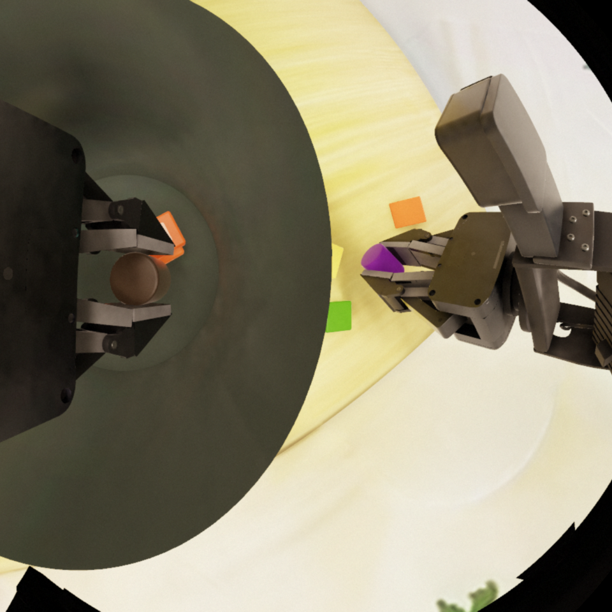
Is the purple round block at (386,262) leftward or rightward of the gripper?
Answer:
Right.
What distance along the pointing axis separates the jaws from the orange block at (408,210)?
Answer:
7.6 in.
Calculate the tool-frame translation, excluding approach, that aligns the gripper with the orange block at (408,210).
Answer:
8.0 in right, then 3.4 in up.
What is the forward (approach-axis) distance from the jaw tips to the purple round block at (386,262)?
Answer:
4.5 in.
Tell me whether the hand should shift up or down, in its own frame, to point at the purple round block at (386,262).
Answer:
Up.
